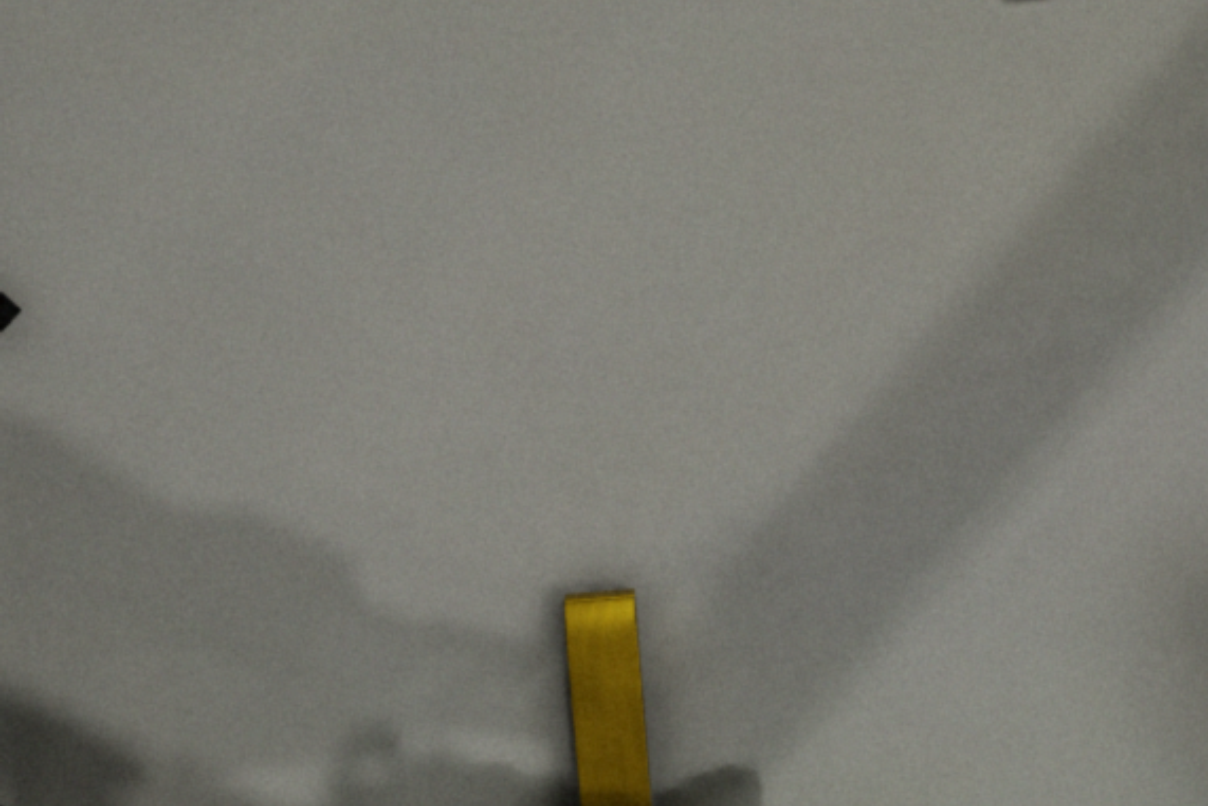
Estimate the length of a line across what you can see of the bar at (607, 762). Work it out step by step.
Physical size ≈ 1.3 cm
Edges: (578, 765), (649, 760)
Apparent size = √((649 − 578)² + (765 − 760)²) = 71 px
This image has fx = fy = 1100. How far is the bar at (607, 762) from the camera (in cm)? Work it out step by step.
Depth = focal length × physical size ÷ apparent size = 1100 × 1.3 ÷ 71 = 20.1 cm
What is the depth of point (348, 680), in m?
0.207
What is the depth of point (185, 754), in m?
0.208
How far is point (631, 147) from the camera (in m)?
0.198
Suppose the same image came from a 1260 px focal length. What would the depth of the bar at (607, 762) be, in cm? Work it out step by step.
Depth = focal length × physical size ÷ apparent size = 1260 × 1.3 ÷ 71 = 23.1 cm
